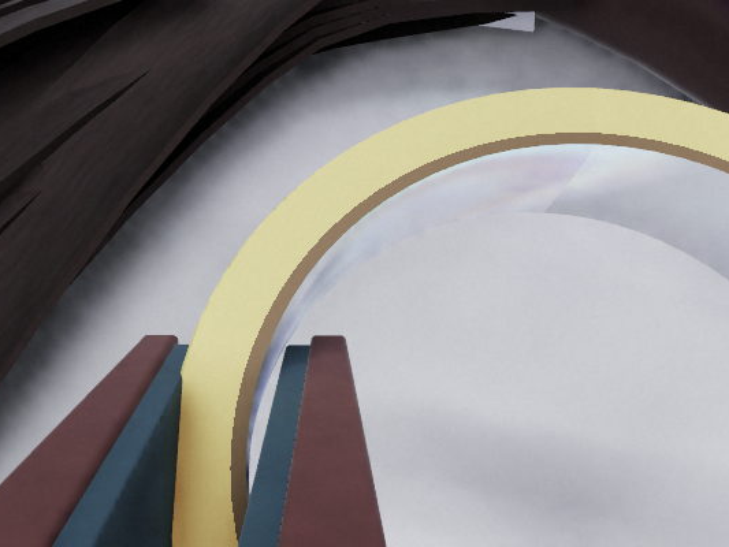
How far is the spot at pixel [52, 54] to the yellow tape roll at [476, 155]? [cm]

13.3cm.

So how far away from us is the yellow tape roll at [476, 155] in this picture? [cm]

11.3cm.

Less than 7.4cm from the camera: is that where the spot at pixel [618, 96] is?

No.

Estimate the distance from the camera to the spot at pixel [11, 137]. [cm]

19.4cm.

